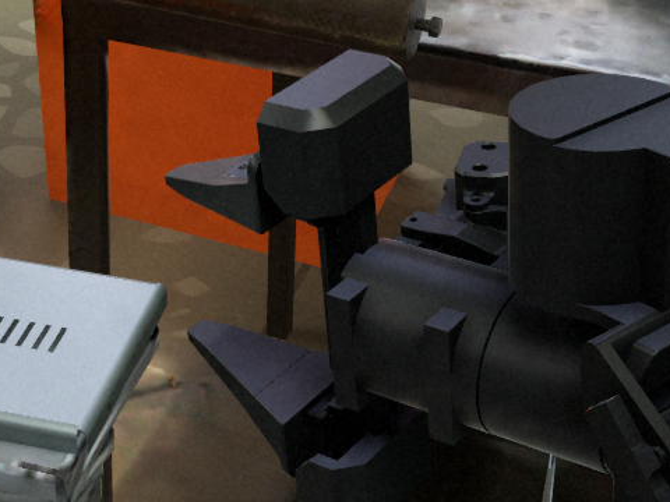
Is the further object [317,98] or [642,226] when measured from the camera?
[317,98]

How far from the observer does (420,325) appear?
527mm

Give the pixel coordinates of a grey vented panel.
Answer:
[77, 303]

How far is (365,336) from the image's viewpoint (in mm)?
539

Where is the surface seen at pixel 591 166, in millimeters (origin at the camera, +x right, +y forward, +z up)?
(76, 453, 25)

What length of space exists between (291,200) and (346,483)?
0.123m

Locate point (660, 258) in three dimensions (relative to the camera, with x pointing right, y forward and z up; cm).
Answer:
(9.9, 46.1, -0.2)

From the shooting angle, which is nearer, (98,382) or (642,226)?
(642,226)

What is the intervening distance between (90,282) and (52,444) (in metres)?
0.098

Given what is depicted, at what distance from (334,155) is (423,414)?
0.464ft

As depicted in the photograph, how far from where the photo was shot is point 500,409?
1.683 ft

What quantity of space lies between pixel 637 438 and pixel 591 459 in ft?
0.174

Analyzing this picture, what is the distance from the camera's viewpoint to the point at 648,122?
0.467m

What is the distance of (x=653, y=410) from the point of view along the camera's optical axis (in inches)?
17.71

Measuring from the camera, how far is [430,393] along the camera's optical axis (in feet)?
1.738

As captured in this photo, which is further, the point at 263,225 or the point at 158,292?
the point at 158,292

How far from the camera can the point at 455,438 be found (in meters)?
0.535

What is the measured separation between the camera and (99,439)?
23.95 inches
